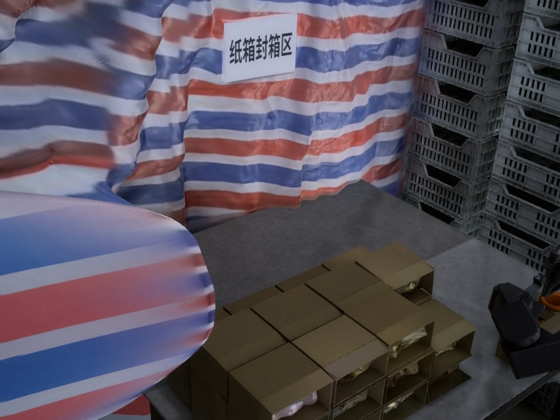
Input: Which object has the greater depth, the surface at (230,228) or the surface at (12,413)?
Output: the surface at (230,228)
Input: need distance the surface at (88,152) to the surface at (337,27)
Output: 3.3 feet
Input: In this picture, how far from the camera is the surface at (186,176)?
Output: 8.8 feet
Input: Distance from camera to the surface at (88,152): does it exceed 4 feet? Answer yes or no.
Output: yes
